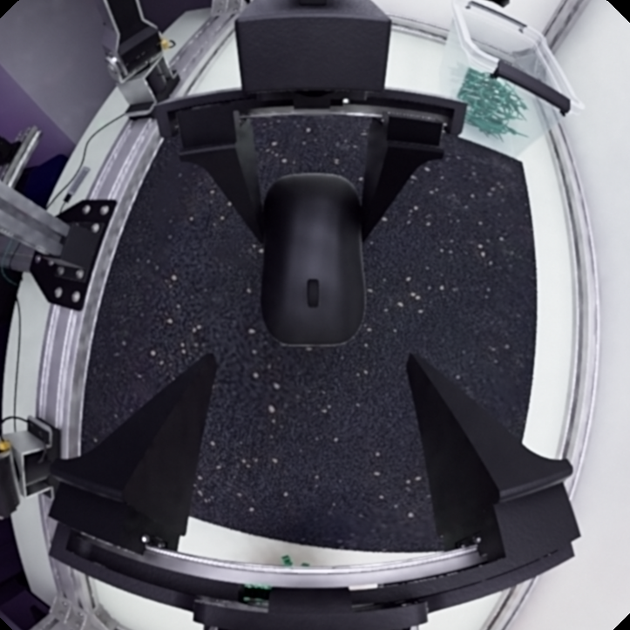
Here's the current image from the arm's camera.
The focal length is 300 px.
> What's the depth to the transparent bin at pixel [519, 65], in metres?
Its depth is about 0.33 metres.
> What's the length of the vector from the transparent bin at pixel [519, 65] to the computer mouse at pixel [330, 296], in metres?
~0.63 metres
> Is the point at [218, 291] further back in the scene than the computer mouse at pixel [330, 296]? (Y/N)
Y.
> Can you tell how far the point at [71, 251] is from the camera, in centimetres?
28 centimetres, roughly.
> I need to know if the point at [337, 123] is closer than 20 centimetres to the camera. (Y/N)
N.
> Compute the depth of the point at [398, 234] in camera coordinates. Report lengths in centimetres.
The depth is 35 centimetres.
